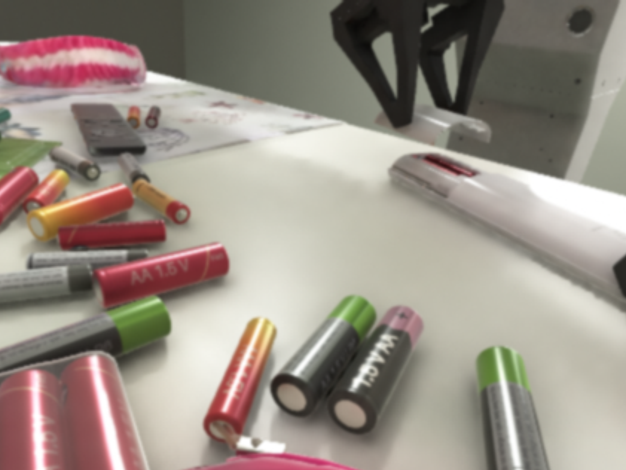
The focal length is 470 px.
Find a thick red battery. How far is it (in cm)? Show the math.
Location: (115, 278)
Opposite edges: (95, 290), (227, 257)
Size in pixels = √((227 - 95)² + (290 - 257)²) = 136 px
Actual size ≈ 4.9 cm
Depth = focal length · actual size / size in pixels = 470 · 4.9 / 136 = 16.9 cm
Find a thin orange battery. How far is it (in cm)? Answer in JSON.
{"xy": [54, 188], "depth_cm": 23.6}
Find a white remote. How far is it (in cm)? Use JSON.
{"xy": [492, 208], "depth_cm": 24.8}
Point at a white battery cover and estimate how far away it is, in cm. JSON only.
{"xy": [426, 133], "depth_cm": 28.1}
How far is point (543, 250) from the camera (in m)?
0.224
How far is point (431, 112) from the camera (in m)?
0.295
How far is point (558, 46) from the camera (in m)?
0.566
